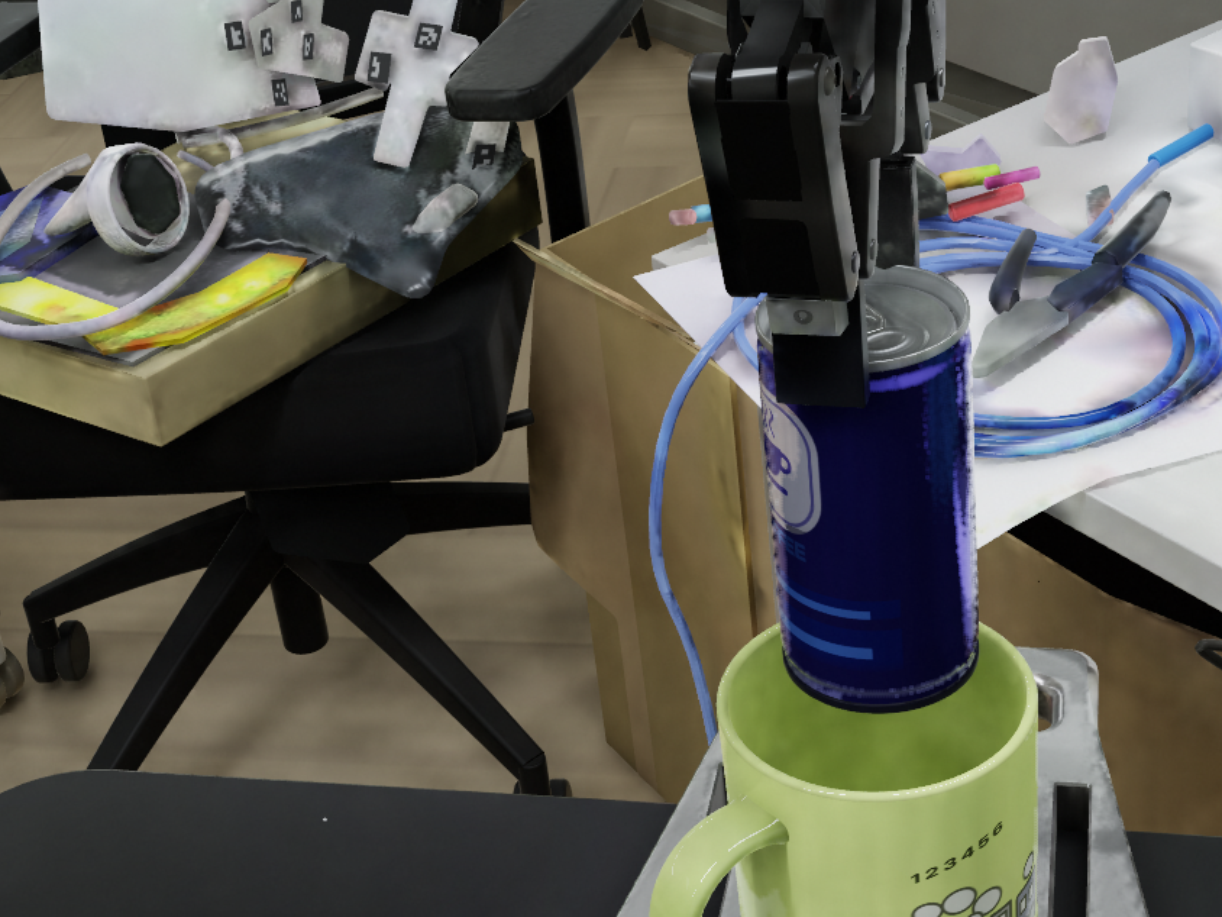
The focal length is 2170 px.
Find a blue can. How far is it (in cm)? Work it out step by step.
Location: (914, 617)
Opposite edges: (768, 498), (974, 483)
Span in pixels = sqrt((974 - 768)^2 + (498 - 483)^2) = 207 px
Actual span: about 5.1 cm
Depth = focal length * actual span / span in pixels = 2170 * 5.1 / 207 = 53.5 cm
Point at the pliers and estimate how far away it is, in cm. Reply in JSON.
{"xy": [1070, 294], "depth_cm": 104.5}
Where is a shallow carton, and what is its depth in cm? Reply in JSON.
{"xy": [194, 325], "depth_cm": 160.1}
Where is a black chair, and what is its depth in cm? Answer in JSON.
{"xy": [327, 530], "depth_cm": 179.1}
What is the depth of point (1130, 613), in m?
1.239
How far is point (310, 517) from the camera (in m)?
1.790
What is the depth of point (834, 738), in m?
0.643
